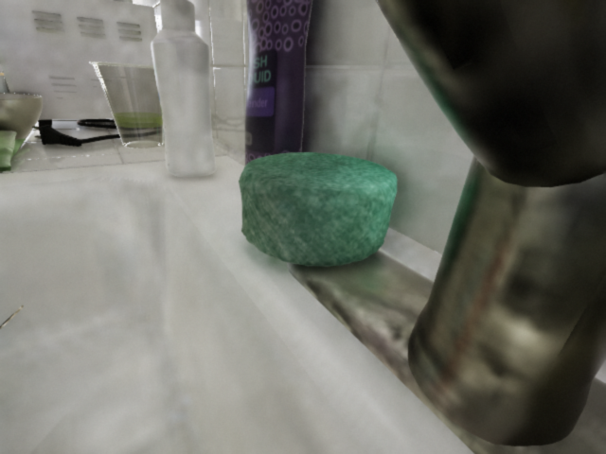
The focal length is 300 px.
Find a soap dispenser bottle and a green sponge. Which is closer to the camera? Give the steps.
Soap dispenser bottle: pixel (190, 153), depth ≈ 32.7 cm
Green sponge: pixel (293, 197), depth ≈ 15.5 cm
Depths: 15.5 < 32.7
Answer: green sponge
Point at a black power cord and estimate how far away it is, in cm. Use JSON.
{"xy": [54, 138], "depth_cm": 42.7}
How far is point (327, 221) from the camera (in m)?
0.159
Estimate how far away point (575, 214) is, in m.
0.065
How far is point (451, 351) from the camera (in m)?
0.097
